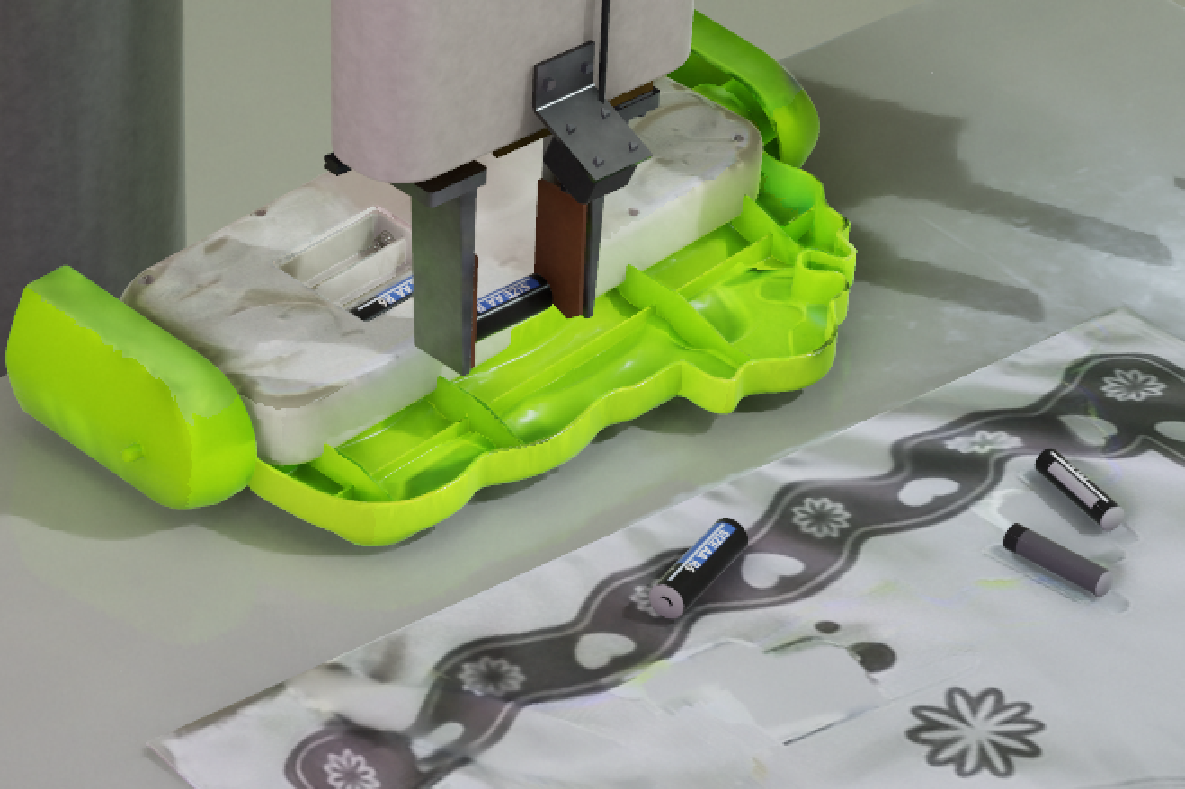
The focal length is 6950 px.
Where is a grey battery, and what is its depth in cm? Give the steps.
Position in the image: (1040, 545)
Opposite edges: (1005, 532), (1111, 587)
Span in pixels = sqrt((1111 - 1005)**2 + (587 - 532)**2) = 119 px
True span ~ 4.4 cm
Depth = focal length * true span / span in pixels = 6950 * 4.4 / 119 = 257.0 cm
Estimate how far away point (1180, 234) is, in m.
2.663
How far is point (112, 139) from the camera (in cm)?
279.0
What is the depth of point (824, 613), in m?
2.452
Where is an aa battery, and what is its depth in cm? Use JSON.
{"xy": [709, 547], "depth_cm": 246.1}
